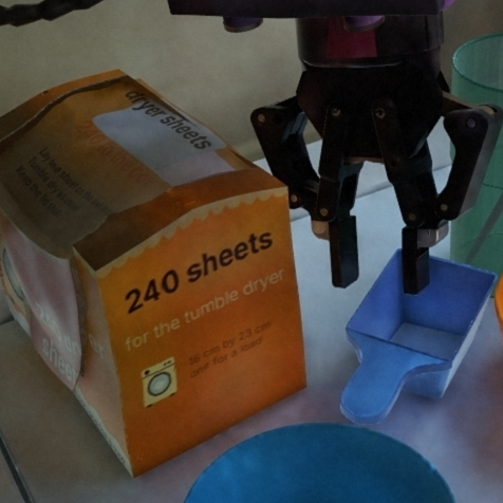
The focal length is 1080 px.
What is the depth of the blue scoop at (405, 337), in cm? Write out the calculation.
Physical span ≈ 6.2 cm
Edges: (356, 310), (458, 366)
Span in the image = sqrt((458 - 356)^2 + (366 - 310)^2) = 116 px
Distance = focal length * physical span / span in the image = 1080 * 6.2 / 116 = 57.7 cm
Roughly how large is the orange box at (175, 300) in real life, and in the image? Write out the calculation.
Physical span ≈ 22.1 cm
Edges: (61, 84), (240, 421)
Span in the image = sqrt((240 - 61)^2 + (421 - 84)^2) = 382 px
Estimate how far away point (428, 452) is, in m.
0.55
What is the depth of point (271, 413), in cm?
57.7
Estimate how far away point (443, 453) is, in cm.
54.7
